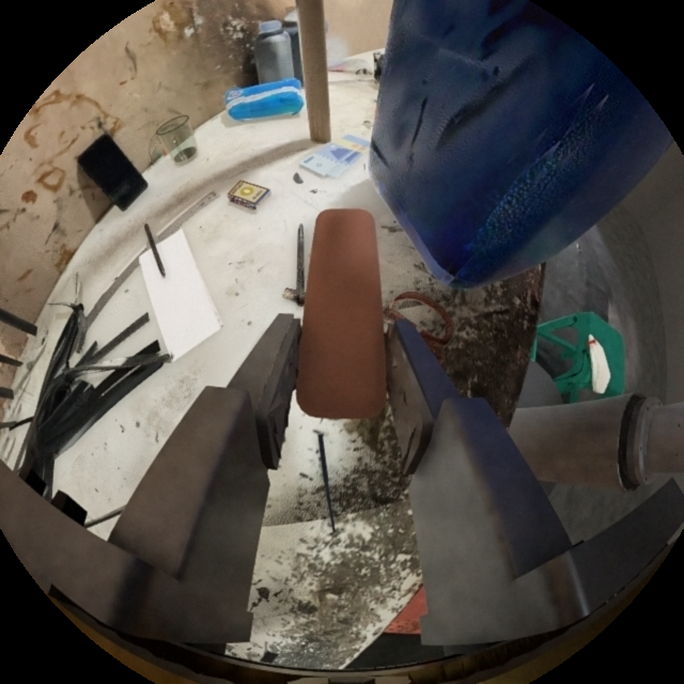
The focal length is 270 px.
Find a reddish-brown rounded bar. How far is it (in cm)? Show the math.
Position in the image: (340, 294)
Opposite edges: (303, 313), (382, 313)
Apparent size = 382 - 303 = 79 px
Physical size ≈ 2.2 cm
Distance from the camera = focal length × physical size / apparent size = 270 × 2.2 / 79 = 7.5 cm
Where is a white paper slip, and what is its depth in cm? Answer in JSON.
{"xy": [180, 302], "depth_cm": 28.7}
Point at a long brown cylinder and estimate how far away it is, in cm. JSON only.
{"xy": [320, 118], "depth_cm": 33.2}
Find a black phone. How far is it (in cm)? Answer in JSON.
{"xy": [115, 179], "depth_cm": 29.1}
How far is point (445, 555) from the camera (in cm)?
2.7
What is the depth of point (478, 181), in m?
0.16
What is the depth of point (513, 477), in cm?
2.4
